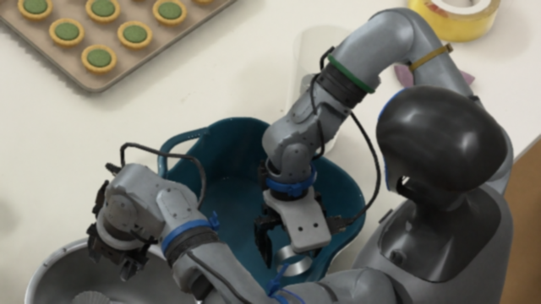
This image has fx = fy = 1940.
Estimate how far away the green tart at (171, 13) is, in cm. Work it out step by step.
Actual size ≈ 4.9 cm
Edge pixels: (153, 13), (187, 13)
Apparent size = 187 - 153 = 34 px
Distance = focal length · actual size / apparent size = 1940 · 4.9 / 34 = 279.6 cm
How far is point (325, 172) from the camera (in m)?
2.531
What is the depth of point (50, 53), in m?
2.681
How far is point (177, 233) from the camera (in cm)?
207.4
